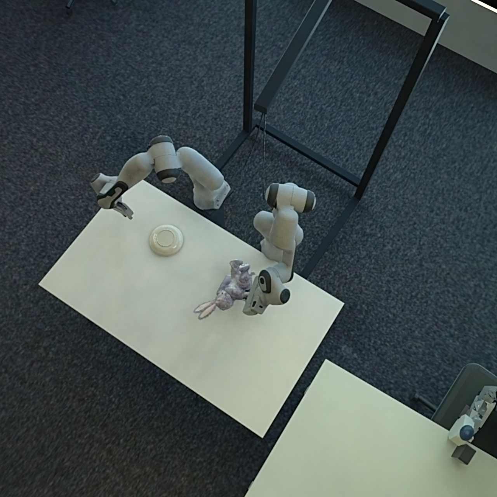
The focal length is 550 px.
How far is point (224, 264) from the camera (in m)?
2.96
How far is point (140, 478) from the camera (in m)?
3.26
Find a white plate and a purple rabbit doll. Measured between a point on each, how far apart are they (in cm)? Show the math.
White plate: pixel (163, 246), depth ~ 294.7 cm
Purple rabbit doll: pixel (228, 297), depth ~ 273.2 cm
Difference in the image plane ~ 43.7 cm
Depth difference = 294.7 - 273.2 = 21.5 cm
Total distance = sqrt(difference in the image plane**2 + depth difference**2) = sqrt(43.7**2 + 21.5**2) = 48.7 cm
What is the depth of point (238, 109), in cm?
419.1
